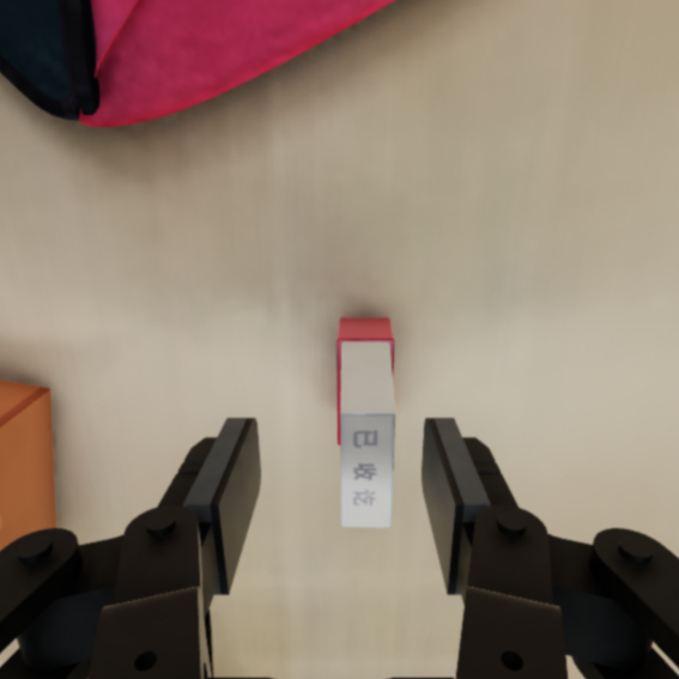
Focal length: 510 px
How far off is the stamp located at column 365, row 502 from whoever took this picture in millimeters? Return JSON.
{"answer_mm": 124}

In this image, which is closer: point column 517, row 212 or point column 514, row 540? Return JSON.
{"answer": "point column 514, row 540"}

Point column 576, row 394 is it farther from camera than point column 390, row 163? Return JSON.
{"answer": true}

